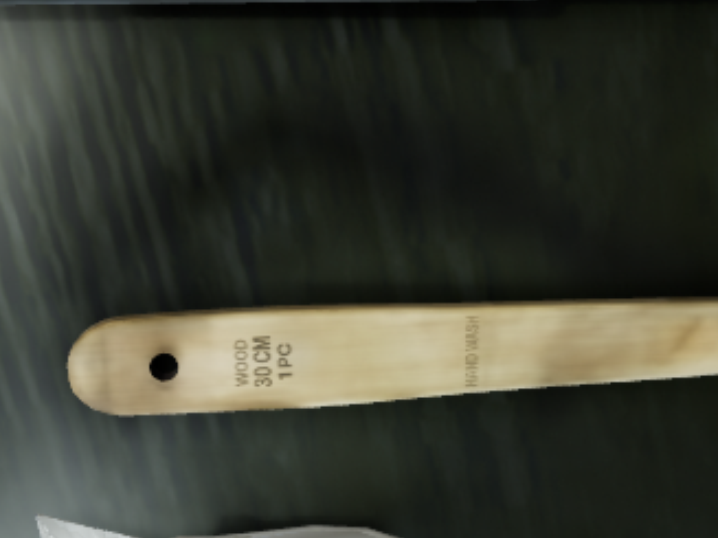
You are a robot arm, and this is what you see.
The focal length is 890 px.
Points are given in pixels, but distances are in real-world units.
<question>Estimate the distance that separates pixel (499, 361) and pixel (385, 471).</question>
<answer>Somewhere around 3.7 cm.</answer>
<question>If you stretched a string from pixel (585, 117) straight to pixel (343, 446), how long would it be?</question>
<answer>roughly 9.0 cm</answer>
<question>Give me the range from the camera to pixel (646, 341).</question>
<answer>20.8 cm or so.</answer>
